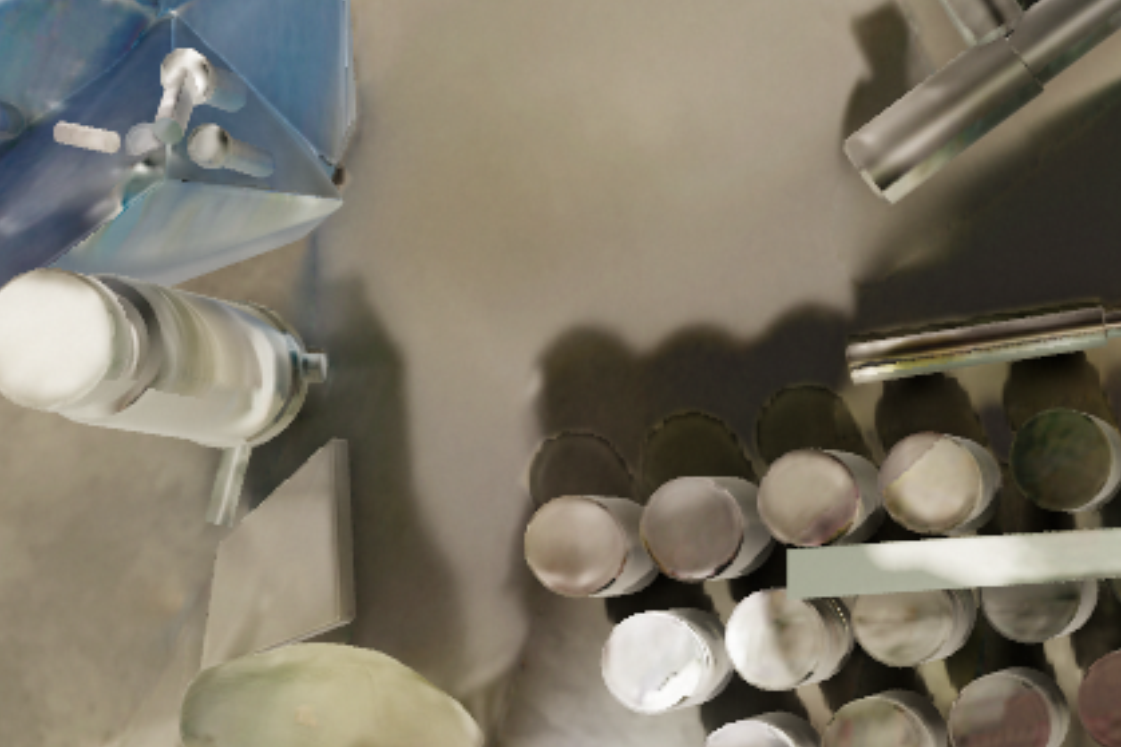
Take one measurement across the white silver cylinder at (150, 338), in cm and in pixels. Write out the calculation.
True span ≈ 5.9 cm
Opposite edges: (134, 430), (160, 286)
Span in the image = √((160 − 134)² + (430 − 286)²) = 146 px
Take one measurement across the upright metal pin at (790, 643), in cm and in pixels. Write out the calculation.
True span ≈ 3.9 cm
Opposite edges: (778, 589), (800, 685)
Span in the image = √((800 − 778)² + (685 − 589)²) = 98 px
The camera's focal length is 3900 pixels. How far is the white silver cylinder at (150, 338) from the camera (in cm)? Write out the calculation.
Depth = focal length × true span ÷ span in the image = 3900 × 5.9 ÷ 146 = 157.6 cm
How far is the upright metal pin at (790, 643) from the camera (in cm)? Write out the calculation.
Depth = focal length × true span ÷ span in the image = 3900 × 3.9 ÷ 98 = 155.2 cm
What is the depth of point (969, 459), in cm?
155.2
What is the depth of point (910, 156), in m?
1.615
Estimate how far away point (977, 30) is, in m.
1.613
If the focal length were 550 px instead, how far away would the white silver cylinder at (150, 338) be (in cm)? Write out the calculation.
Depth = focal length × true span ÷ span in the image = 550 × 5.9 ÷ 146 = 22.2 cm
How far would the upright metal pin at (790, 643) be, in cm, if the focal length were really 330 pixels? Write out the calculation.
Depth = focal length × true span ÷ span in the image = 330 × 3.9 ÷ 98 = 13.1 cm
